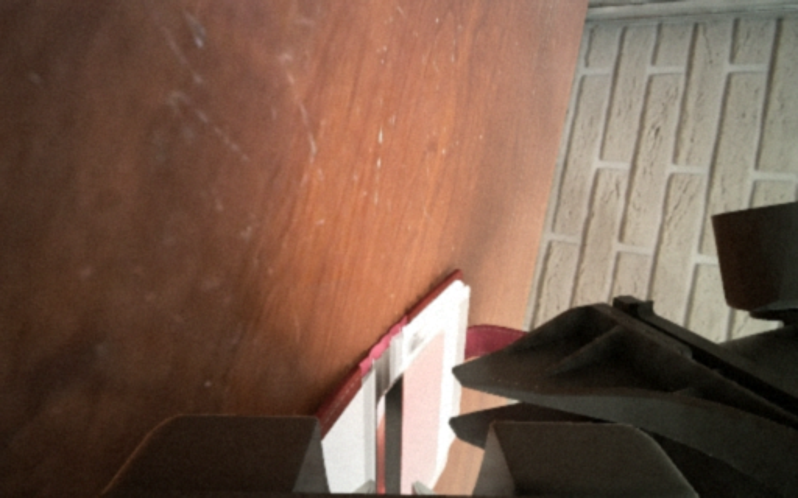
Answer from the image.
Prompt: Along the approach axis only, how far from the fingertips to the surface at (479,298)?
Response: 6 inches.

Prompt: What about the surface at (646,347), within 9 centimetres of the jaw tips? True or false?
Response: False.

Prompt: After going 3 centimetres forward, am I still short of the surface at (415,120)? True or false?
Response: True.

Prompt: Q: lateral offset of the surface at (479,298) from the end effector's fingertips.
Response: Right 2 inches.

